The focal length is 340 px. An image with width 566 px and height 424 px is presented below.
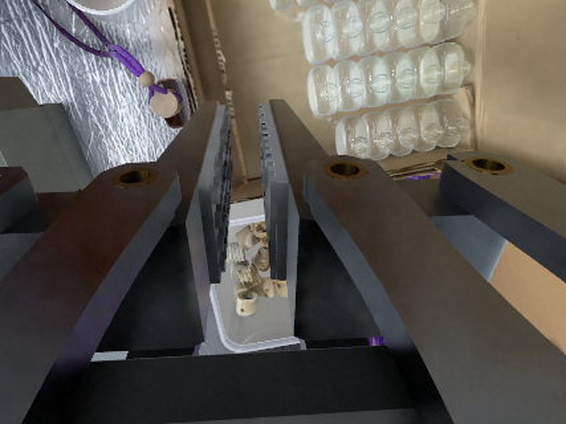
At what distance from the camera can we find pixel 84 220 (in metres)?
0.035

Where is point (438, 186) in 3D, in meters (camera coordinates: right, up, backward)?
(0.023, 0.004, -0.052)

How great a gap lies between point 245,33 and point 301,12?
4.7 cm

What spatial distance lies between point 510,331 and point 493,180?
0.086ft

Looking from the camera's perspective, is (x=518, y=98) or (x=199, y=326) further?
(x=518, y=98)

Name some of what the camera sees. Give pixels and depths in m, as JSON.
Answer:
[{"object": "clear container", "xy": [345, 129], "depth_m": 0.271}]

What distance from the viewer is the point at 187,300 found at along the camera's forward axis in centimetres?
4.9

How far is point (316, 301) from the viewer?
52 millimetres

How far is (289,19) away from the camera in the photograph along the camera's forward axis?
269mm

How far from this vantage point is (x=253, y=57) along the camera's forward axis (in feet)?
0.902

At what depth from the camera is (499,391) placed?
0.067ft

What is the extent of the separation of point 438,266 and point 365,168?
20 millimetres

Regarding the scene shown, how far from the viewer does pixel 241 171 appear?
30.5 cm

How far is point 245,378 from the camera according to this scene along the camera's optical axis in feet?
0.083

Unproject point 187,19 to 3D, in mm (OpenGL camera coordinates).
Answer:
(-75, 150, -260)

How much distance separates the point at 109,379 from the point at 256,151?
0.284m

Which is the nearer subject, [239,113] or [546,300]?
[546,300]

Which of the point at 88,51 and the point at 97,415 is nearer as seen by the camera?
the point at 97,415
